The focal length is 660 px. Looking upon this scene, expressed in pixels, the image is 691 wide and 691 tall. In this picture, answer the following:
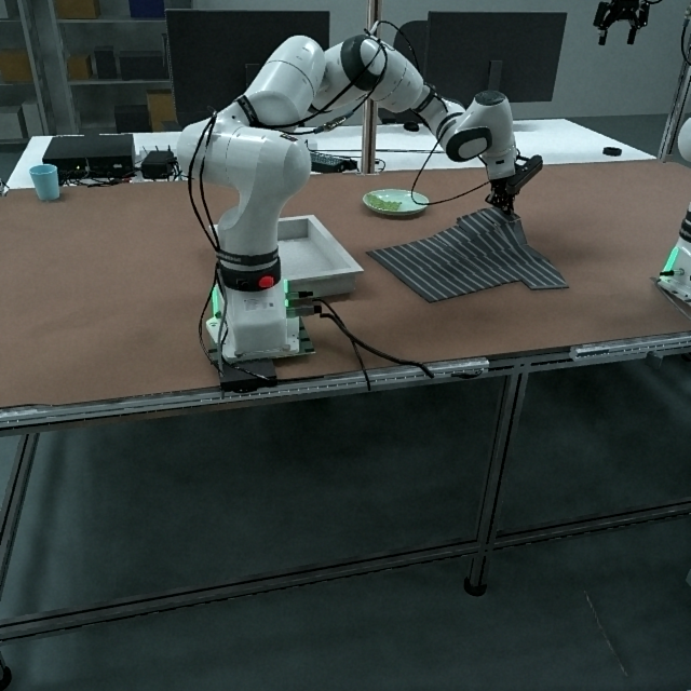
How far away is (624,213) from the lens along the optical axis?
2018mm

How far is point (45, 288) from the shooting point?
4.875 ft

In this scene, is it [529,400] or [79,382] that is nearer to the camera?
[79,382]

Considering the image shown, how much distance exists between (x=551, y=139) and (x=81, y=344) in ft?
7.391

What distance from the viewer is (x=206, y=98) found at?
249.7cm

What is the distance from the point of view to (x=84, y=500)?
197.0 centimetres

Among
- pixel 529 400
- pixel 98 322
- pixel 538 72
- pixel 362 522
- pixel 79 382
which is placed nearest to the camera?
pixel 79 382

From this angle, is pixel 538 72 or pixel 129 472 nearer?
pixel 129 472

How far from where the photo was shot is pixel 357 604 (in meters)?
1.682

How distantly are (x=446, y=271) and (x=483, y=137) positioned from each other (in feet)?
1.063

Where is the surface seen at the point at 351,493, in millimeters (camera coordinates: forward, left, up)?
(2021, -18, -457)

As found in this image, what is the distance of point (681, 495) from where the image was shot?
2052 millimetres

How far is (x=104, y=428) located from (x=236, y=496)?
593 mm

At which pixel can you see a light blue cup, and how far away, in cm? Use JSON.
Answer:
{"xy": [44, 176], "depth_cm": 192.2}

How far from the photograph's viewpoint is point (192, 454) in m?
2.161

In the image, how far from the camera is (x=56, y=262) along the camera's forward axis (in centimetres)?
160.7

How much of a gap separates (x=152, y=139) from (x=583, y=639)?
2313mm

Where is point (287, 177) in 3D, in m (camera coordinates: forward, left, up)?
(1.103, 0.097, 0.282)
